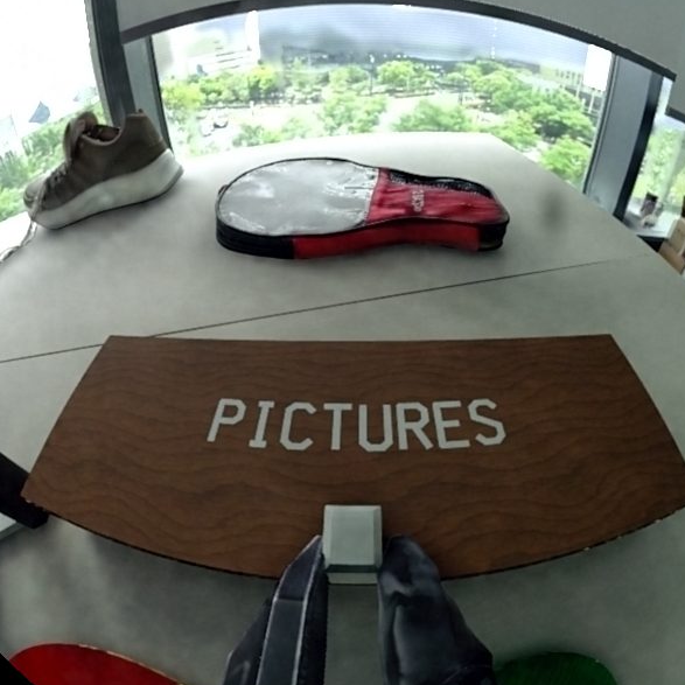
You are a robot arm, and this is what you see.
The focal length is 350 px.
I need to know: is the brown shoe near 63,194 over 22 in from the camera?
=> No
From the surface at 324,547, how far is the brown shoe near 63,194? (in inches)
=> 19.6 in
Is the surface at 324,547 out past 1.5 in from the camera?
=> Yes
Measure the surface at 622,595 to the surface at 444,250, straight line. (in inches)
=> 10.3 in
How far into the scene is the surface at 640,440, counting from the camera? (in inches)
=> 4.0 in
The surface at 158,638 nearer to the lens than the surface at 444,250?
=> Yes
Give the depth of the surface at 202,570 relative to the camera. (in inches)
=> 4.8 in
